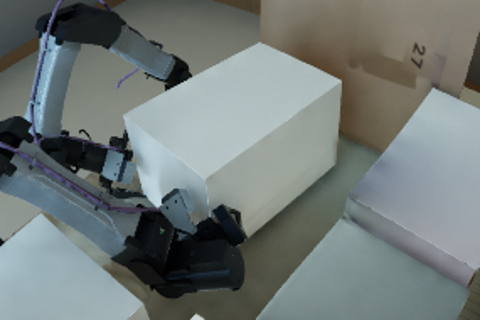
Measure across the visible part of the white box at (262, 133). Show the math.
Physical size ≈ 42.8 cm
Edge pixels: (146, 196), (341, 91)
Apparent size = √((341 - 146)² + (196 - 91)²) = 221 px
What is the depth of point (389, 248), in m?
0.623
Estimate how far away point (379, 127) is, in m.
0.964
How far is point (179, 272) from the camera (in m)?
0.620
